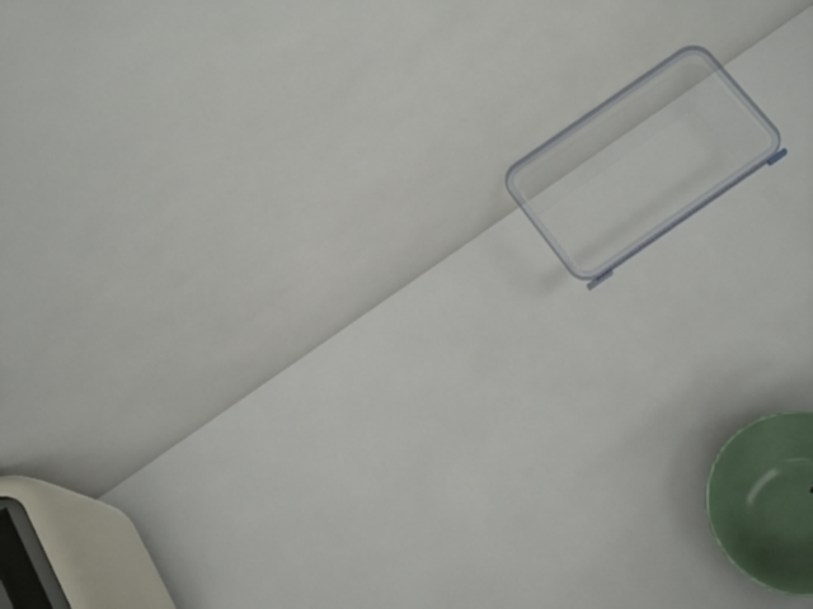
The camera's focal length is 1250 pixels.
Figure out the length of the clear plastic container at (678, 130).

187 millimetres end to end.

Determine whether the clear plastic container at (678, 130) is wider than 50 millimetres. (Y/N)

Y

